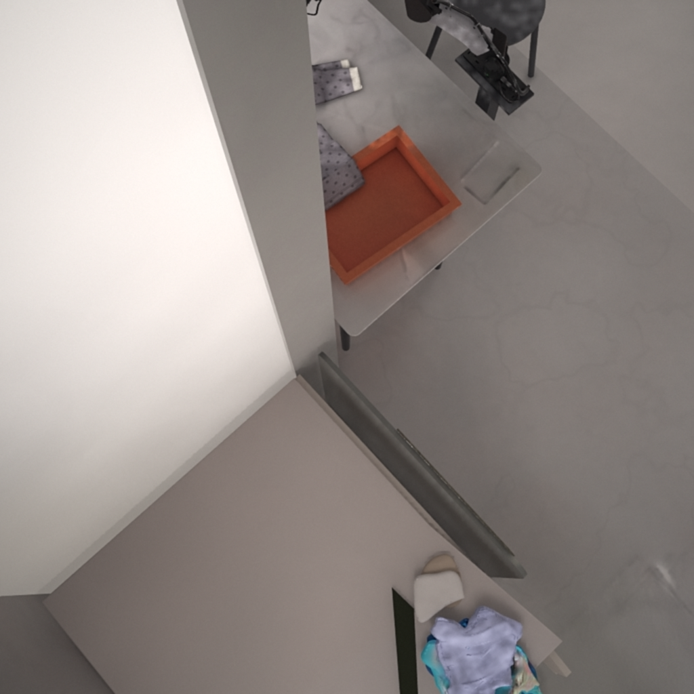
- Next: depth of the board seen at x=483, y=539 minus depth of pixel x=71, y=327. Tell me briefly.
- In this image, the board seen at x=483, y=539 is behind pixel x=71, y=327 by roughly 3.8 ft.
- How far into the scene is pixel x=478, y=526, counting from the camera? Tell me briefly.
- From where the picture was taken, pixel x=478, y=526 is about 7.9 ft away.
- Find the distance between pixel x=269, y=671 and the camera. Tell me briefly.
- The camera sees pixel x=269, y=671 at a depth of 7.7 ft.
- Which object has the greater depth, pixel x=610, y=2 or pixel x=518, y=159? Tell me briefly.
- Of pixel x=610, y=2 and pixel x=518, y=159, the one sitting further away is pixel x=610, y=2.
- Find the depth of pixel x=204, y=619. Tell me briefly.
- The distance from the camera to pixel x=204, y=619 is 7.8 ft.
